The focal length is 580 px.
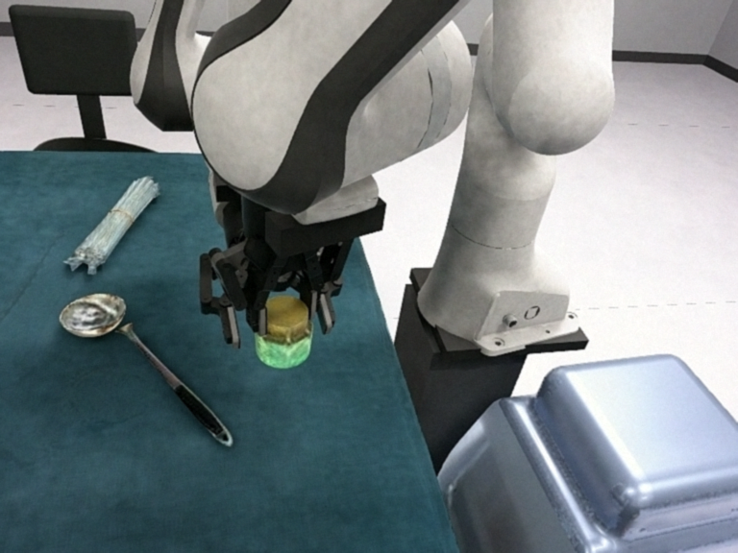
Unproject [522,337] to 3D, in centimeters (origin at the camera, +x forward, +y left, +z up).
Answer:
(75.9, -20.1, -8.0)

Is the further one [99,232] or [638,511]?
[99,232]

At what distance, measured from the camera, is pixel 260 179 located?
29.0 cm

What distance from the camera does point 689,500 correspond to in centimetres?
60.1

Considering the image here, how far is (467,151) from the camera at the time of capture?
665 millimetres

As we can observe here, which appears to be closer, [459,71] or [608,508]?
[459,71]

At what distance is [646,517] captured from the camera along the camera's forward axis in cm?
59.4

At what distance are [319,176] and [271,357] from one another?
1.054 feet

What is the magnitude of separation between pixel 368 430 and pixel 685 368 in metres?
0.416

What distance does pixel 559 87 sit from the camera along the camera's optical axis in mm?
493

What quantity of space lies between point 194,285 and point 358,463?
1.141ft

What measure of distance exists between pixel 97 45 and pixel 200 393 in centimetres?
105.6

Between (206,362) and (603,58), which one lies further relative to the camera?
(206,362)

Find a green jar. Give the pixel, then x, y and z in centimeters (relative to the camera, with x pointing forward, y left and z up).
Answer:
[273, 348], at (56.1, 9.2, -6.9)

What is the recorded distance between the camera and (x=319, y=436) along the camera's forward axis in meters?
0.625

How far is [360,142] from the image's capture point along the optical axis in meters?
0.296

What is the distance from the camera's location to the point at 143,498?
1.796 feet

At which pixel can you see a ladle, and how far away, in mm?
[104, 306], 725 mm

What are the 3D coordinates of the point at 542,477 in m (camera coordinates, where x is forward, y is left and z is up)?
(0.679, -0.203, -0.236)
